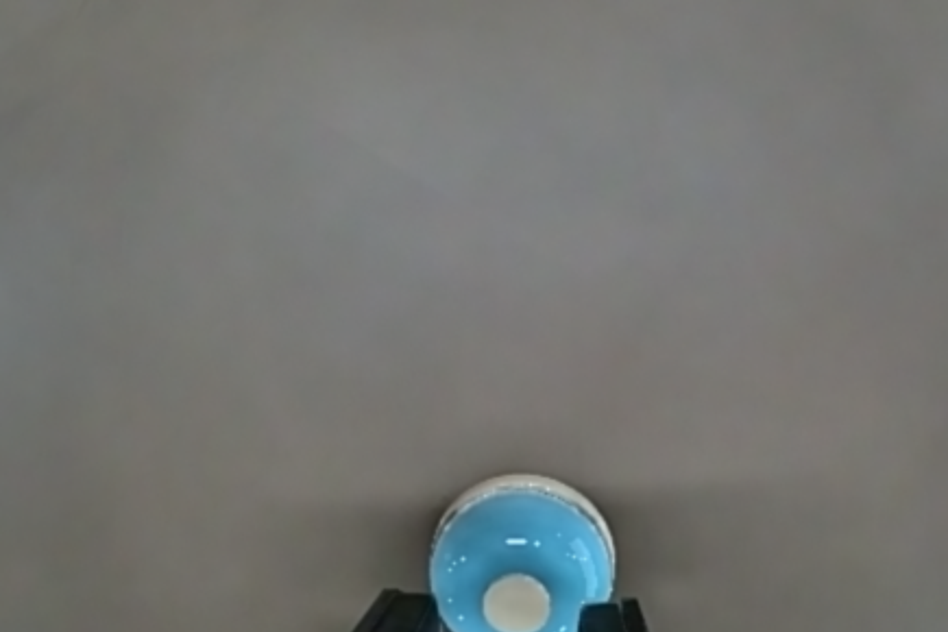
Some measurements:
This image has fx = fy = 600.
In the pointing direction, the distance still to close between the jaws and the spot at pixel [179, 367] is 4.6 cm.
Counting only the direction the gripper points, the spot at pixel [508, 539] is ahead of the jaw tips by 1.3 cm.
Only counting the approach direction, the spot at pixel [667, 617] is forward of the fingertip plane by 4.6 cm.
